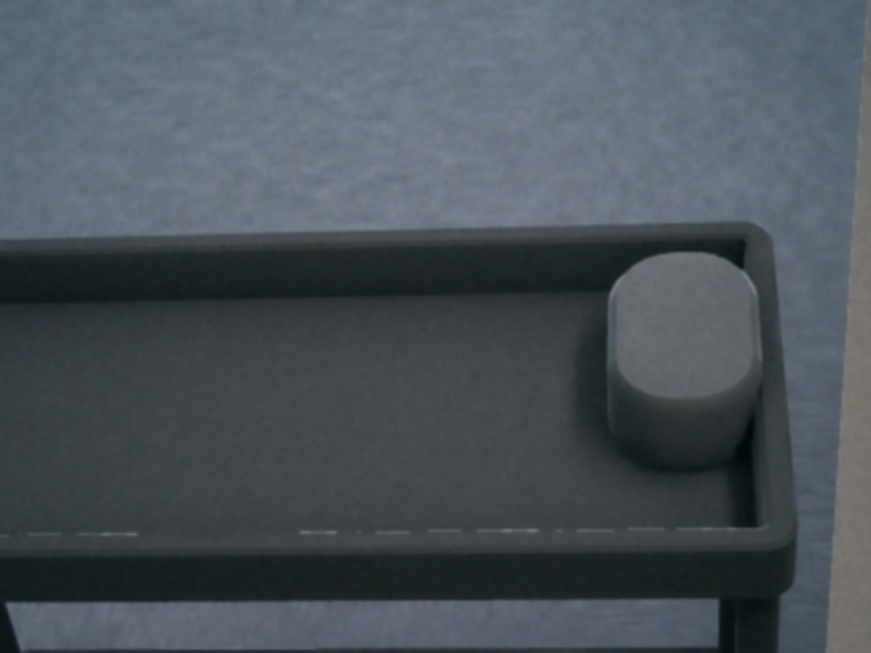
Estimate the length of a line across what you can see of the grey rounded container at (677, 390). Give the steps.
Physical span ≈ 6.4 cm
Edge pixels: (608, 360), (761, 360)
Apparent span = 761 - 608 = 153 px
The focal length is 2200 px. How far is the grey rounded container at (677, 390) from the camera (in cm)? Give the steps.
Depth = focal length × physical span / apparent span = 2200 × 6.4 / 153 = 92.0 cm
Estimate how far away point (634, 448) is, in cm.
92.5
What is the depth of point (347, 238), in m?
1.011
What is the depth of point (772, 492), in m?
0.870
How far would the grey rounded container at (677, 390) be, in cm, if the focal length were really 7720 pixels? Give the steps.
Depth = focal length × physical span / apparent span = 7720 × 6.4 / 153 = 322.9 cm
